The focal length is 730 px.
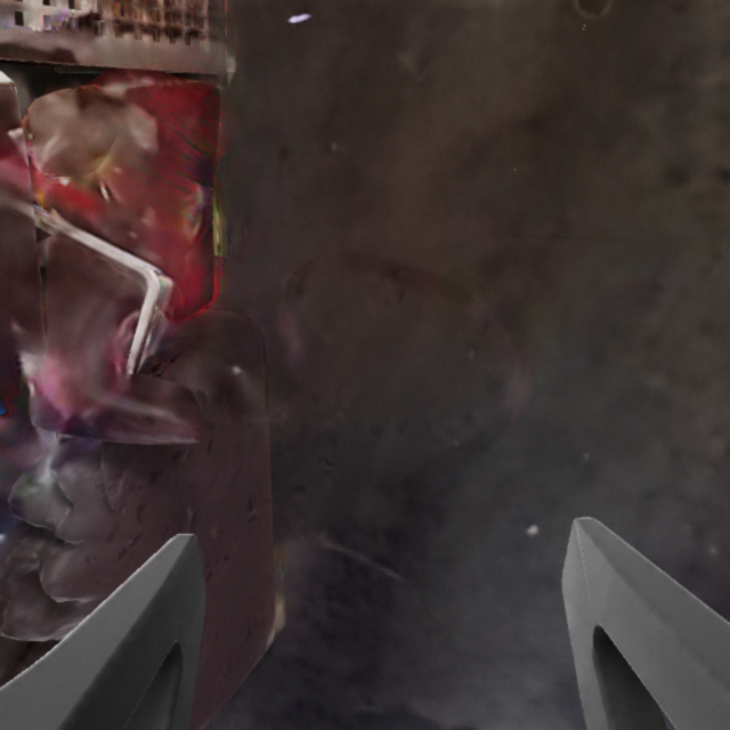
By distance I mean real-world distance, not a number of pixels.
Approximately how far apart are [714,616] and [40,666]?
0.226ft

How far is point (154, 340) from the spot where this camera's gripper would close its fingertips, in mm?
1037

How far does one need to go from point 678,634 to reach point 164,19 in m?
0.841

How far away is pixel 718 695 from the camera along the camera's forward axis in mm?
65

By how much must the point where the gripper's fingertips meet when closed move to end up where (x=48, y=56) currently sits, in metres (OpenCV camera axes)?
(-0.271, -0.290, 0.510)

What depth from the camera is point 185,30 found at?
81.7 centimetres

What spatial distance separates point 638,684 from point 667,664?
0.074ft

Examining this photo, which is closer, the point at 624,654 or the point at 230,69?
the point at 624,654

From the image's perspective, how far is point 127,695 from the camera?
0.257ft

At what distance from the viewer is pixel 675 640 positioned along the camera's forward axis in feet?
0.239

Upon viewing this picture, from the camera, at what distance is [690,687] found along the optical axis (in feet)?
0.229

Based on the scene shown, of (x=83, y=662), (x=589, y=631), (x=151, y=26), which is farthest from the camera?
(x=151, y=26)

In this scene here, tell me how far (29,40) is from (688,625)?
0.672m

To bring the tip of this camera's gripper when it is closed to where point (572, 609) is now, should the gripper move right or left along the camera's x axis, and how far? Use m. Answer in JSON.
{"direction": "right", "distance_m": 0.027}

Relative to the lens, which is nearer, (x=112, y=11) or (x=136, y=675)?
(x=136, y=675)

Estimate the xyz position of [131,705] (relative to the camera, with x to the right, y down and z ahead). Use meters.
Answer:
(-0.025, 0.037, 0.080)

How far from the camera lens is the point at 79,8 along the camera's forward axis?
657 millimetres

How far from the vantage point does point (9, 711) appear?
6.6 cm

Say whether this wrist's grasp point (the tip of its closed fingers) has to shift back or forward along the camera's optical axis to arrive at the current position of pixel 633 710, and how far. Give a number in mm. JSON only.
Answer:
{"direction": "back", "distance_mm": 18}

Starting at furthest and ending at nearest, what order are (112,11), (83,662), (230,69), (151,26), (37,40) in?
1. (230,69)
2. (151,26)
3. (112,11)
4. (37,40)
5. (83,662)

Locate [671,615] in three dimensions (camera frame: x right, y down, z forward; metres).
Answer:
(0.032, 0.026, 0.077)

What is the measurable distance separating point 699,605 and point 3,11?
65.6 centimetres

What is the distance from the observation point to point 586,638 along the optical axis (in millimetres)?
99

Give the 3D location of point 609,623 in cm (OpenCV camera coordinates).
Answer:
(3.0, 3.2, 9.0)

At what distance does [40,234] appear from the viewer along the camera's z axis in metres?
1.173

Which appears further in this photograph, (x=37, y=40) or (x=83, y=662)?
(x=37, y=40)
